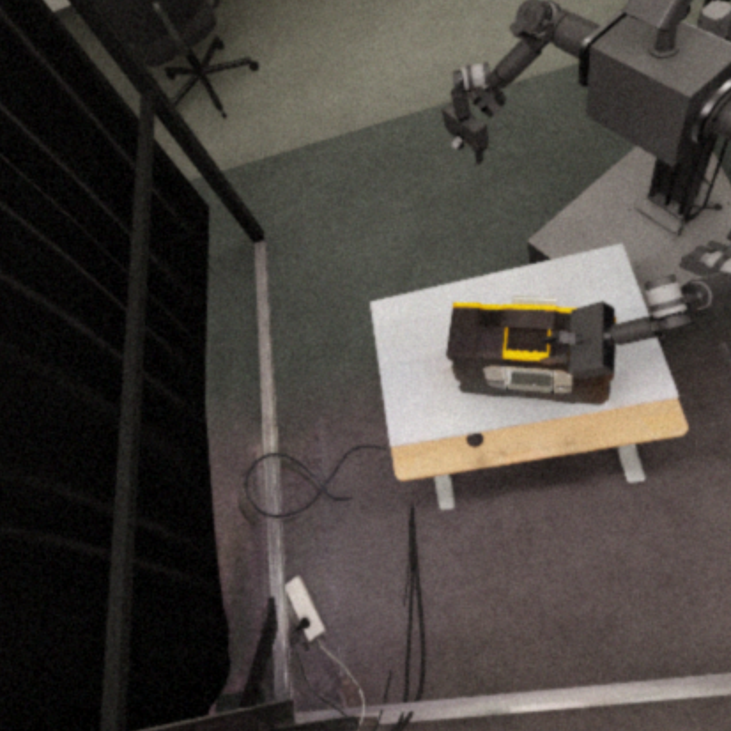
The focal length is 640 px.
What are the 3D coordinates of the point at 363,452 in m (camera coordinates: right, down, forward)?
(-0.014, 0.347, 2.615)

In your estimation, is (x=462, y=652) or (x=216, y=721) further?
(x=462, y=652)

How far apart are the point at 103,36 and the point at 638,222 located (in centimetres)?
195.3

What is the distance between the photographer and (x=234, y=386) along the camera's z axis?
2.885m

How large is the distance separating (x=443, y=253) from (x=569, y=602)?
1474 mm

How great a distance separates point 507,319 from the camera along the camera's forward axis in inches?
64.75

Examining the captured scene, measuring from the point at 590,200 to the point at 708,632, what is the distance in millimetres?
1493

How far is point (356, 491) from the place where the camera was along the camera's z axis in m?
2.563

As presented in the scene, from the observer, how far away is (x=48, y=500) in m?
1.602

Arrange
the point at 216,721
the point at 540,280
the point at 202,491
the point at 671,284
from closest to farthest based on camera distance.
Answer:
1. the point at 671,284
2. the point at 216,721
3. the point at 540,280
4. the point at 202,491

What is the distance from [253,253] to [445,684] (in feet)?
6.699

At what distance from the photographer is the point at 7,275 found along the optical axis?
1700mm

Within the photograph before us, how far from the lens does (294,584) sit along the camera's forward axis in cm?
246.2

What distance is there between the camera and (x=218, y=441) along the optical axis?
280.2 cm

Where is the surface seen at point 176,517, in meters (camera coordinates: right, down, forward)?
(-0.703, 0.557, 2.339)

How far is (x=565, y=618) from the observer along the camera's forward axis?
2.227m

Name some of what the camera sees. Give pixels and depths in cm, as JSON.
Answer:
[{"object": "white power strip", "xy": [305, 600], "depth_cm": 243.0}]

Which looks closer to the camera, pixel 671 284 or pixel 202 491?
pixel 671 284
